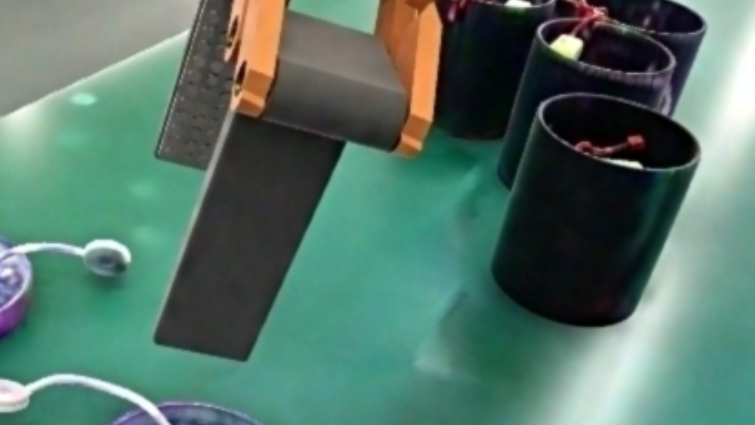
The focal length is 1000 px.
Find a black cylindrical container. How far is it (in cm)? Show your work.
Pixel: (563, 237)
Edges: (557, 321), (630, 101)
Size in the image = √((630 - 557)² + (321 - 101)²) = 232 px
Physical size ≈ 9.3 cm
Distance = focal length · physical size / size in the image = 1000 · 9.3 / 232 = 40.1 cm
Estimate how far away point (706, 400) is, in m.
0.366
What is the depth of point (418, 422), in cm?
33.8
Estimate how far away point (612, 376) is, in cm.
37.1
